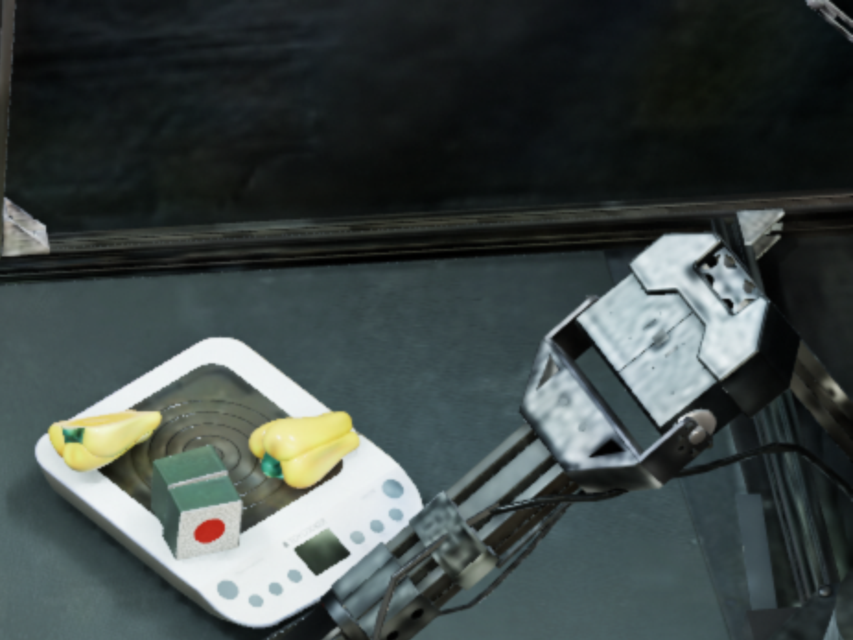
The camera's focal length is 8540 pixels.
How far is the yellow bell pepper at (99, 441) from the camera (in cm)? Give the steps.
Real size ≈ 5.5 cm
Endpoints: (55, 449), (150, 433)
Size in the image = √((150 - 55)² + (449 - 433)²) = 96 px
Distance = focal length · real size / size in the image = 8540 · 5.5 / 96 = 489.3 cm
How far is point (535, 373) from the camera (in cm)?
434.5
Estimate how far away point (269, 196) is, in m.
4.92
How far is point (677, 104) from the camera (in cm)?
489.3
